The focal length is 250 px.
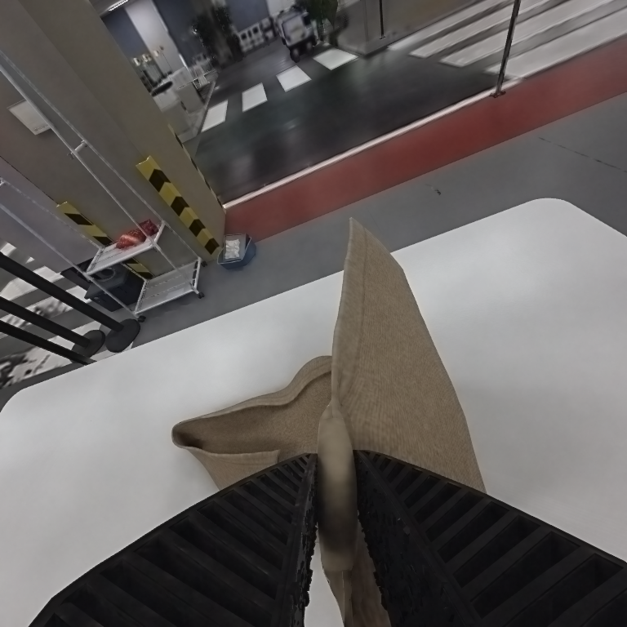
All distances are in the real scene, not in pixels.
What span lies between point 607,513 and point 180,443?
1.505ft

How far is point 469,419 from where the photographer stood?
287 mm

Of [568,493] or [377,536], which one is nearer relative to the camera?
[377,536]

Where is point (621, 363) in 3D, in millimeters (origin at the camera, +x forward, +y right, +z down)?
(274, 337, 55)

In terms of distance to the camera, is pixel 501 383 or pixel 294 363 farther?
pixel 294 363

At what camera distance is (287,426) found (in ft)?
1.037

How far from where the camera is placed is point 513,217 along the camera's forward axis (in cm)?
43.0

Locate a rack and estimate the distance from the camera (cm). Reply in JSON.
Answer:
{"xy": [183, 276], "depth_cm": 175.3}

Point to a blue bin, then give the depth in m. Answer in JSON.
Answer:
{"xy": [245, 258], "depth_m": 1.933}

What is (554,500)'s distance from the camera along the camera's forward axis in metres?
0.232

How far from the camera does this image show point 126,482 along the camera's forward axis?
37.0 cm

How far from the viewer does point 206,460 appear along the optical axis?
1.085 feet

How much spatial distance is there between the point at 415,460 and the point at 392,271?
5.87 inches

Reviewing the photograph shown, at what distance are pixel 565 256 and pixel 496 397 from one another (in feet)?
0.805

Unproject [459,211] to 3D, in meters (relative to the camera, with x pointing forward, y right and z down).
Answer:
(1.583, 0.922, -0.643)

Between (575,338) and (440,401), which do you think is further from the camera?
(575,338)

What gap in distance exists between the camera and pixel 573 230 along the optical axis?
1.253ft

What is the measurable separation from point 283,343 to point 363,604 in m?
0.369

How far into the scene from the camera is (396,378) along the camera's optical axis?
4.98 inches
